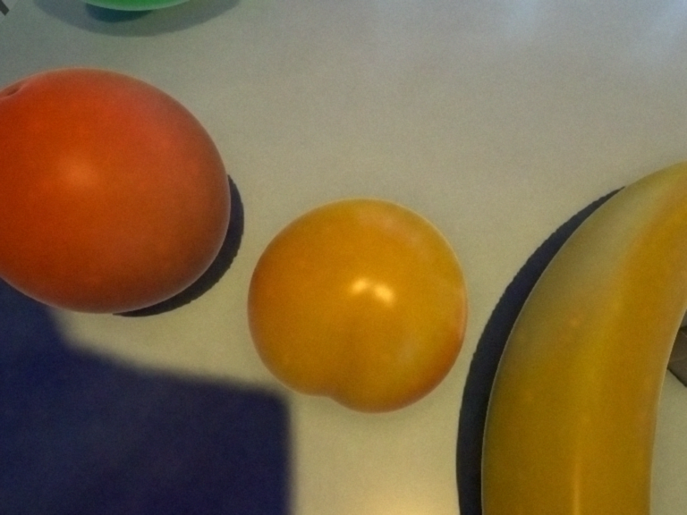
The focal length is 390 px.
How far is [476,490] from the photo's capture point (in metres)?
0.114

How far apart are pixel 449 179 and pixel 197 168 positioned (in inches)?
4.02

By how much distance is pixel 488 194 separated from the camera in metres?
0.159

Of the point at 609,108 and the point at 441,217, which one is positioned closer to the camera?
the point at 441,217

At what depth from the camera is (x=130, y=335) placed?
0.453 feet

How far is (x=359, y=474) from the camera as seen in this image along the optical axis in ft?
0.384

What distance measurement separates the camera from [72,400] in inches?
5.09

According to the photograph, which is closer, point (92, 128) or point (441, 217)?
point (92, 128)

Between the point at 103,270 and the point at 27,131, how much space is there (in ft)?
0.113

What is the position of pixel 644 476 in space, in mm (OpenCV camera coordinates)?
(67, 49, 87)

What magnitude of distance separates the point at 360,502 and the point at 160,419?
68mm

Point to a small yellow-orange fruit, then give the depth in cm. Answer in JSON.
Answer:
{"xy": [341, 314], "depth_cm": 8.4}

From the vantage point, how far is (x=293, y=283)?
0.088 meters

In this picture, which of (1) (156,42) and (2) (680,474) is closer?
(2) (680,474)

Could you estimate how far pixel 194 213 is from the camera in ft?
0.347

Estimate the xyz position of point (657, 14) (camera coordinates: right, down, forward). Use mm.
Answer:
(166, -128, 205)

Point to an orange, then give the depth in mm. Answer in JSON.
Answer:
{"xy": [106, 163], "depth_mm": 90}

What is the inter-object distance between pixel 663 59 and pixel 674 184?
0.112 m

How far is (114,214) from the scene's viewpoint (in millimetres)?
92
